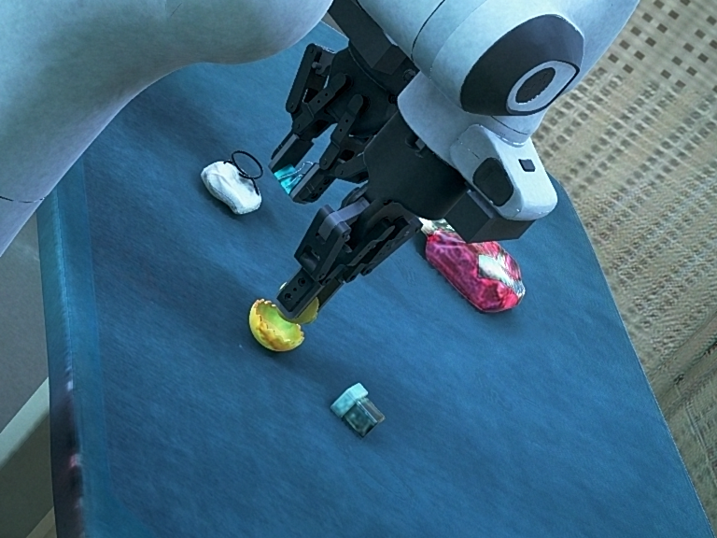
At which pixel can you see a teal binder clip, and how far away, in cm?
(288,175), 185.8 cm

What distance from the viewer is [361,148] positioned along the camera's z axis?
1.834 meters

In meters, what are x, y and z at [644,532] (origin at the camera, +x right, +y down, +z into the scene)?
(0.238, 0.220, 1.901)

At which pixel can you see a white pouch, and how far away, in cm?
(234, 191), 180.9 cm

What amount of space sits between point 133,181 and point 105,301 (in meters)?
0.195

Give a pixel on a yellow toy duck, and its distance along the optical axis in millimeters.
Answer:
(306, 319), 1664 millimeters

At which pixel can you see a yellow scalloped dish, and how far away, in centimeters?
(262,327), 166.2 centimeters

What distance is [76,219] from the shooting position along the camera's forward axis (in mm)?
1633

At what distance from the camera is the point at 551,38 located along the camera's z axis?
146.0 cm

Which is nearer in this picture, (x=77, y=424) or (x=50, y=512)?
(x=77, y=424)

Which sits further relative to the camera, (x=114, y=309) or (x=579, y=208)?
(x=579, y=208)

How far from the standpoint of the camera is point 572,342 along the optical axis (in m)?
2.124

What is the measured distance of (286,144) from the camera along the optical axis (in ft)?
6.081

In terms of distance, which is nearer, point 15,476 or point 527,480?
point 527,480

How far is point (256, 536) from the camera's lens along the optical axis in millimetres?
1469

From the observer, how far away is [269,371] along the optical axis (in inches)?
65.28

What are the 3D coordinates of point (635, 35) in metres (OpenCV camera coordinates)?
(0.297, -0.250, 2.447)

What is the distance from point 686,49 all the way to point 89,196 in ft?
3.224

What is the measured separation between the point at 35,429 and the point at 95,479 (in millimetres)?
915

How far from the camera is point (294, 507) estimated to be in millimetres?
1532

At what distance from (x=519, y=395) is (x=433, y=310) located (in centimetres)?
10.3
